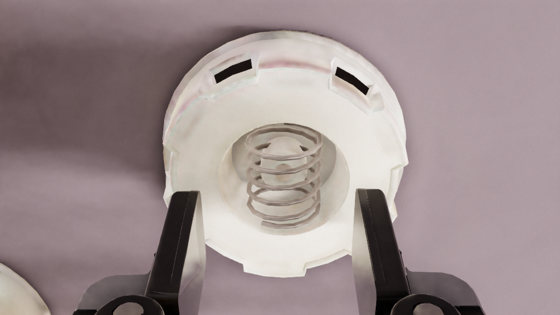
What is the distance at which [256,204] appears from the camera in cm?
16.8

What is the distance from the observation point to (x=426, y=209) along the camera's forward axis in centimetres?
17.9

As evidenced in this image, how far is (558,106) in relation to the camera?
0.163 m

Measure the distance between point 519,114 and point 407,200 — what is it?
0.038 meters

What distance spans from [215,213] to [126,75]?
4.2 centimetres

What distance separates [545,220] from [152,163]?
114 mm

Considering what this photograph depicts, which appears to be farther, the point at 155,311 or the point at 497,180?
the point at 497,180

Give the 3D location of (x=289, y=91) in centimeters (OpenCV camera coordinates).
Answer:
(0.2, -1.5, 14.2)

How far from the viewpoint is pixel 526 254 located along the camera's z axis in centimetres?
18.7

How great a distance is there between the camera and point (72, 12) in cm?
15.2

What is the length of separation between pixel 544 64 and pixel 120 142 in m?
0.113

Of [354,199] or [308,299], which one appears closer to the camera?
[354,199]

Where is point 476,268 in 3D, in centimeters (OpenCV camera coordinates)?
(6.0, 3.4, 19.0)

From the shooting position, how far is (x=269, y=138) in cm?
16.3

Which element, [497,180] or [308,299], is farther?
[308,299]

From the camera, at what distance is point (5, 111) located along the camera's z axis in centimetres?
16.6

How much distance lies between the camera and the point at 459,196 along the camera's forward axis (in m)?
0.177

